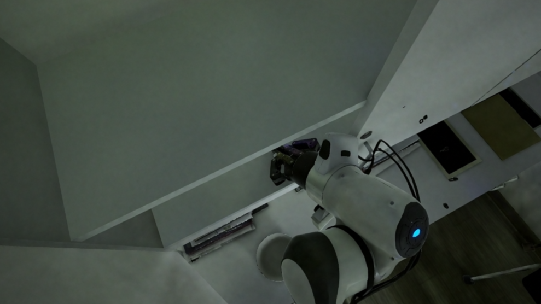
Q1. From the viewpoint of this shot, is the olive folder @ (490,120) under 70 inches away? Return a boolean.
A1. True

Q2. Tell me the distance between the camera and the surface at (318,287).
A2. It's 13.0 inches away.

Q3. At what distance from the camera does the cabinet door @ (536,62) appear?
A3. About 24.9 inches.

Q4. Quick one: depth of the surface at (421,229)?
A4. 13.2 inches.

